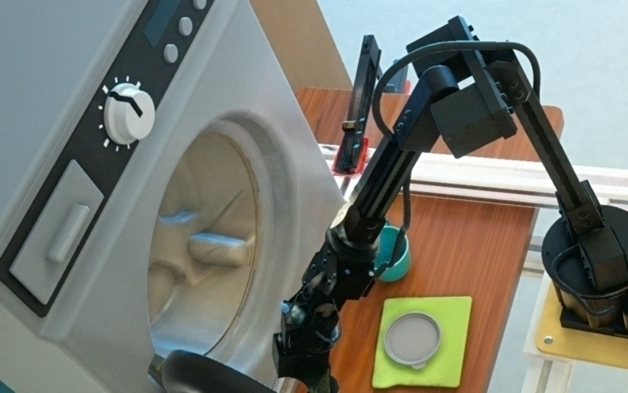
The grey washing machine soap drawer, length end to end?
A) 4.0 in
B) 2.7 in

A

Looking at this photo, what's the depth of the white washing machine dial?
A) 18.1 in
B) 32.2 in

B

